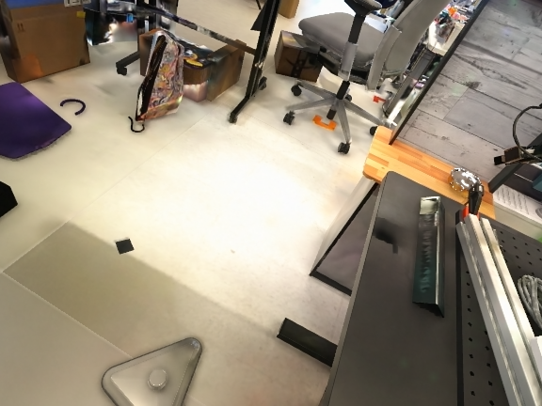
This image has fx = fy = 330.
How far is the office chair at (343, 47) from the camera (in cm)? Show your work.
Actual span ~ 58.7 cm
Opposite edges: (299, 23), (396, 76)
Span in the image = sqrt((396 - 299)**2 + (76 - 23)**2) = 111 px
Distance from the camera = focal length * actual span / span in the image = 330 * 58.7 / 111 = 174.5 cm
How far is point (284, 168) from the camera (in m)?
1.753
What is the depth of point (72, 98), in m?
1.704
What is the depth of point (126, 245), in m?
1.238
